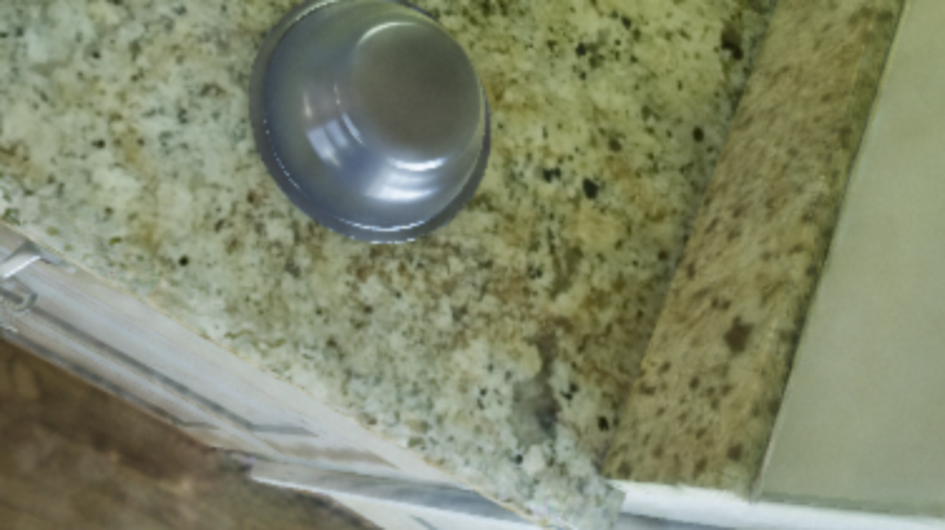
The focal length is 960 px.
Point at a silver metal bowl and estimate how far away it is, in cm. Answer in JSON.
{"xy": [345, 96], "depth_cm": 45.8}
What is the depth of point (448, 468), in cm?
51.4
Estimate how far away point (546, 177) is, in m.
0.56
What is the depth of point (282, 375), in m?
0.48
